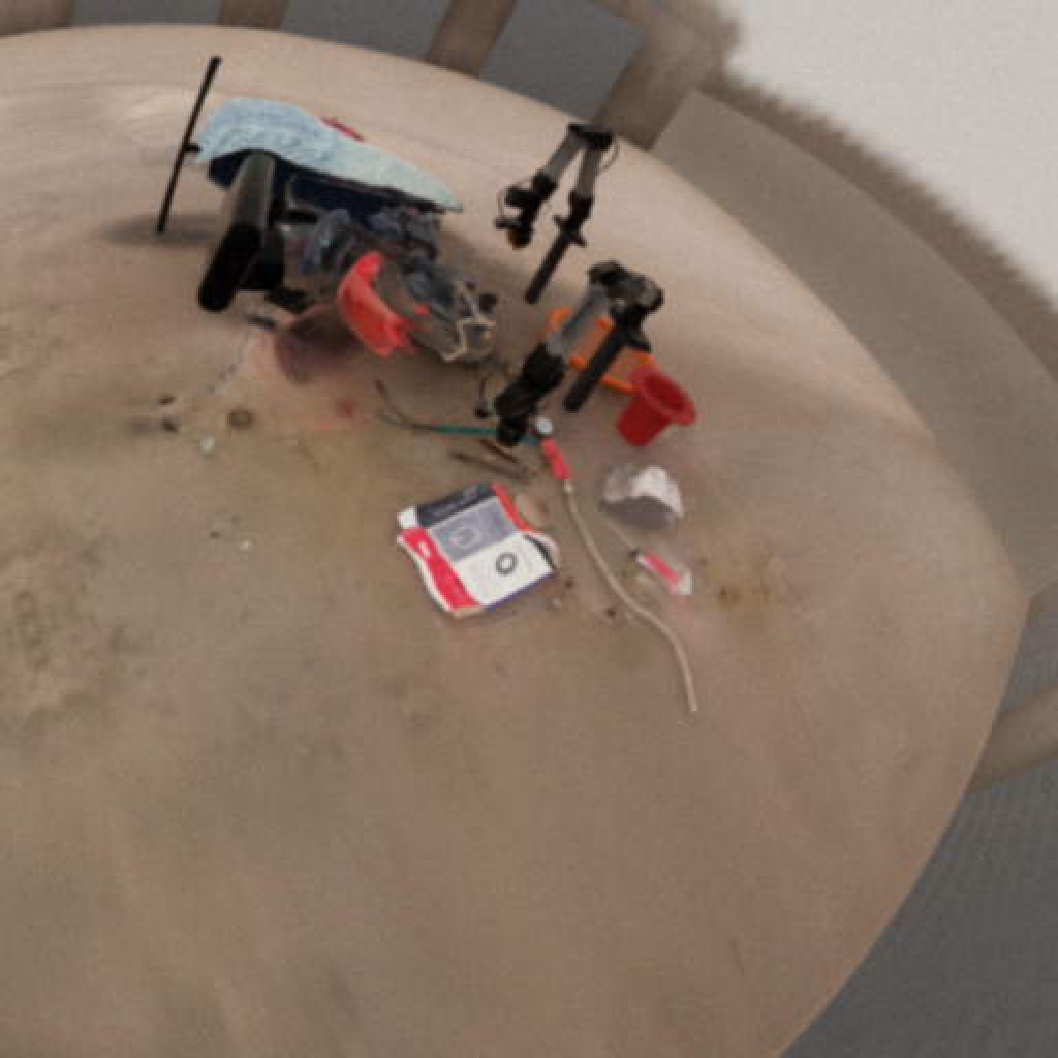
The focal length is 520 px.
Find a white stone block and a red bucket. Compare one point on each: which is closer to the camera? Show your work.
White stone block: at (633, 494), depth ≈ 130.7 cm
Red bucket: at (637, 424), depth ≈ 155.3 cm
Comparison: 130.7 < 155.3
Closer to the camera: white stone block
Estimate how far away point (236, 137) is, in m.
0.979
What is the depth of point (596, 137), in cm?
129.6
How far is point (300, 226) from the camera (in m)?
1.053
